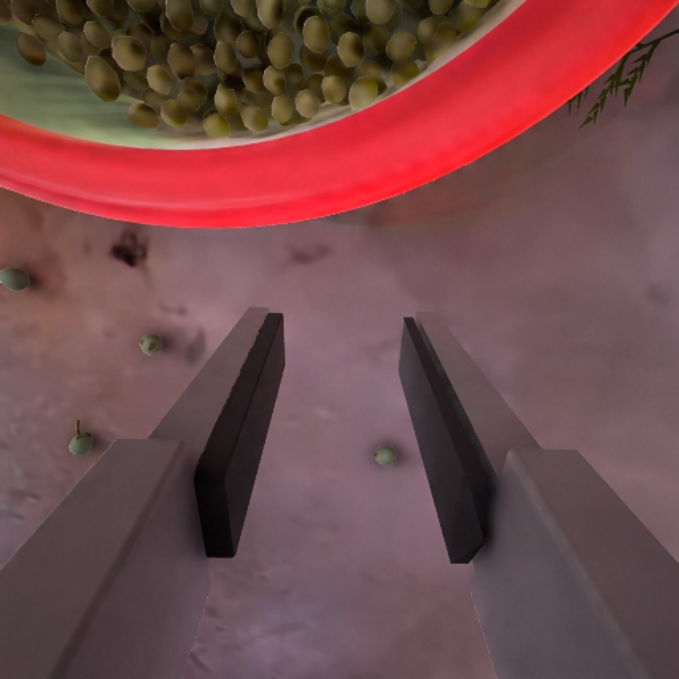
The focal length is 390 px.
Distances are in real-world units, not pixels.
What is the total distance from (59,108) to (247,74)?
0.074 meters

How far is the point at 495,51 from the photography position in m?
0.110

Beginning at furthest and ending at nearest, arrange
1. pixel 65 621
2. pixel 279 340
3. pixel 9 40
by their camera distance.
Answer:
pixel 9 40 → pixel 279 340 → pixel 65 621

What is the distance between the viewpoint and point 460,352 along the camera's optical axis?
2.49 inches

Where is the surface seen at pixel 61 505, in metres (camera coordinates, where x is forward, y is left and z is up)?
(0.029, 0.021, -0.012)

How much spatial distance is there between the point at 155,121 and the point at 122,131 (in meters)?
0.017

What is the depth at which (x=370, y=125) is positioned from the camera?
4.60 inches

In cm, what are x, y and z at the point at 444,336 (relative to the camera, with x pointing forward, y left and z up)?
(6.9, -1.9, 0.1)

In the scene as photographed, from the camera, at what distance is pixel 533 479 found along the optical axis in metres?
0.033

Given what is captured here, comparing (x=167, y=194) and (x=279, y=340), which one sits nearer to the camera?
(x=279, y=340)

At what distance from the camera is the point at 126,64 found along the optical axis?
0.494 ft

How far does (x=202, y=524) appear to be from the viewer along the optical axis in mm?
40

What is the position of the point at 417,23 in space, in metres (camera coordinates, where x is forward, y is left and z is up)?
(0.162, -0.032, 0.132)

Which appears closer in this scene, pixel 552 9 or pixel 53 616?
pixel 53 616

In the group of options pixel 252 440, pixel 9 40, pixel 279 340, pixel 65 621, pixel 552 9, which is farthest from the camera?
pixel 9 40

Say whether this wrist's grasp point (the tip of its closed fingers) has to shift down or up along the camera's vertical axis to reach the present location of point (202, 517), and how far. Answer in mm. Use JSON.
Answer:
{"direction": "down", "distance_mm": 18}

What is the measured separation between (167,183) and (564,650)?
13.7 centimetres

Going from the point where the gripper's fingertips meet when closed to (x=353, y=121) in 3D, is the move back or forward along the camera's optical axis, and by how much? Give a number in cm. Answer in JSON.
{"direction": "forward", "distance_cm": 3.7}

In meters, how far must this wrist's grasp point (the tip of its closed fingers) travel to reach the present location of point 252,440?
0.035

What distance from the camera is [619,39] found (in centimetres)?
10.9

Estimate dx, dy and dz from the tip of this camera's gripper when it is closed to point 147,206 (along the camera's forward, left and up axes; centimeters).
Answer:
(4.3, 6.2, 4.3)

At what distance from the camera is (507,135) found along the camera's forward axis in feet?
0.395

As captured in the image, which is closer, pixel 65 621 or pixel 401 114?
pixel 65 621

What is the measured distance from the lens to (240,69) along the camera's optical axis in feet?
0.549

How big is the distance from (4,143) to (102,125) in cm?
4.0
